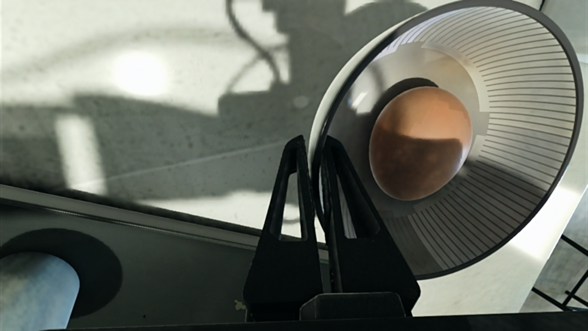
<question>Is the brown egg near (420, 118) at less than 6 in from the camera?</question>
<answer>Yes.</answer>
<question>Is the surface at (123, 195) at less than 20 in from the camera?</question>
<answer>Yes.</answer>
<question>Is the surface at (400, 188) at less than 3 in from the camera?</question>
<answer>No.</answer>
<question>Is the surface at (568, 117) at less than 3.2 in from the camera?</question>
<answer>No.</answer>
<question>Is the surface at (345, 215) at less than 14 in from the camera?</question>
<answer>Yes.</answer>
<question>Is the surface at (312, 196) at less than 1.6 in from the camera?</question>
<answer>No.</answer>
